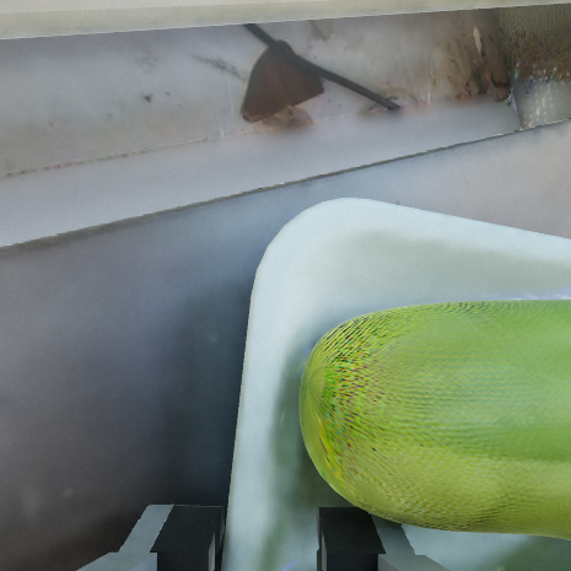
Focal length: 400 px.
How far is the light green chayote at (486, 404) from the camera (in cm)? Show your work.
Actual size ≈ 4.0 cm
Endpoints: (486, 299), (486, 532)
Size in the image = 532 − 299 = 233 px
Distance = focal length × actual size ÷ size in the image = 400 × 4.0 ÷ 233 = 6.9 cm
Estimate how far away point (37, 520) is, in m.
0.086
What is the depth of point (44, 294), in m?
0.089
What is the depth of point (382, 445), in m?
0.060
